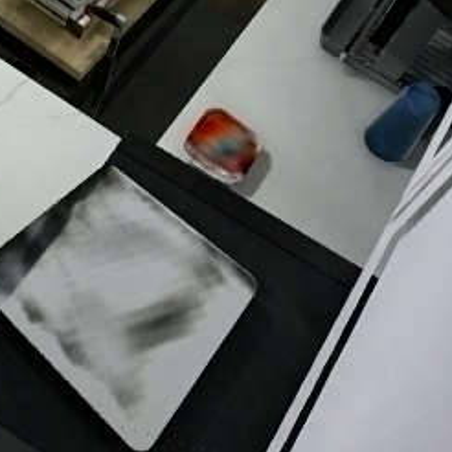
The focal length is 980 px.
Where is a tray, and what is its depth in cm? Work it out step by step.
Pixel: (101, 294)
Endpoints: (43, 213), (201, 371)
Span in the image = sqrt((201 - 43)**2 + (371 - 213)**2) = 223 px
Physical span ~ 22.8 cm
Depth = focal length * physical span / span in the image = 980 * 22.8 / 223 = 100.2 cm
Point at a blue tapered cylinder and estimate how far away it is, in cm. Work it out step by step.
Pixel: (386, 146)
Endpoints: (374, 154), (437, 91)
Span in the image = sqrt((437 - 374)**2 + (154 - 91)**2) = 89 px
Physical span ~ 14.9 cm
Depth = focal length * physical span / span in the image = 980 * 14.9 / 89 = 164.1 cm
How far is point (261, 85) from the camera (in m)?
1.67
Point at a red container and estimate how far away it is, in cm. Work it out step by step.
Pixel: (206, 142)
Endpoints: (194, 126), (251, 164)
Span in the image = sqrt((251 - 194)**2 + (164 - 126)**2) = 69 px
Physical span ~ 10.6 cm
Depth = focal length * physical span / span in the image = 980 * 10.6 / 69 = 150.6 cm
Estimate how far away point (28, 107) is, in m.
1.54
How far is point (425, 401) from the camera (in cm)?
58.5
